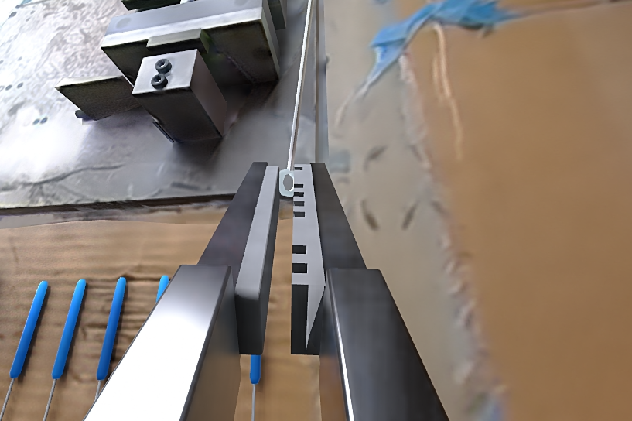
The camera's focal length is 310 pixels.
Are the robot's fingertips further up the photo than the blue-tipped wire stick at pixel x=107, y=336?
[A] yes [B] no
[A]

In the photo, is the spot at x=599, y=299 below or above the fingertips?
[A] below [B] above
[A]

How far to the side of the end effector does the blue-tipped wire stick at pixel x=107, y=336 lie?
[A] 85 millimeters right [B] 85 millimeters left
[B]

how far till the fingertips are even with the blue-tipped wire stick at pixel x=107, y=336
29 millimeters

